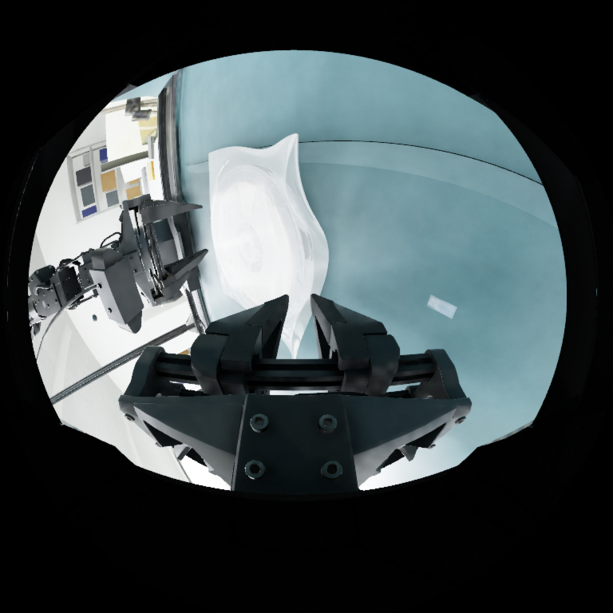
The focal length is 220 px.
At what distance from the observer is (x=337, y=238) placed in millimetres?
153

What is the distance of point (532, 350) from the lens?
0.076 meters

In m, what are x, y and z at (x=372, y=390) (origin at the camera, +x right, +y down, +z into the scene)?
(0.027, 0.035, 0.083)

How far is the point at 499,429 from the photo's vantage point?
0.333 ft

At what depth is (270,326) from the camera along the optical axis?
0.362 feet

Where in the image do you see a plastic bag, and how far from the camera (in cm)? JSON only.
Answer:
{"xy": [257, 240], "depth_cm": 20.3}

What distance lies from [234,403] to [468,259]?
0.410ft

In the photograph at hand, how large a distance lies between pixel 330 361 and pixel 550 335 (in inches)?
4.94

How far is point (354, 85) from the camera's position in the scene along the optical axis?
0.084 metres

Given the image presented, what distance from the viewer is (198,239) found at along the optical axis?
376 mm

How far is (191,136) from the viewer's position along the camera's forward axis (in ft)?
0.827

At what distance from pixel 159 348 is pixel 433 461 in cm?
26.3

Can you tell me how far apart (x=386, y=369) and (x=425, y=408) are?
0.022 metres

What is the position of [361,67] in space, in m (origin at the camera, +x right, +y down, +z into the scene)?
(0.034, -0.147, 0.073)

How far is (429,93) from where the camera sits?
0.062 meters

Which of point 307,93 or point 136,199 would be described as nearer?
point 307,93

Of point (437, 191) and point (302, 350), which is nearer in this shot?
point (437, 191)

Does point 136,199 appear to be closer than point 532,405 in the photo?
No
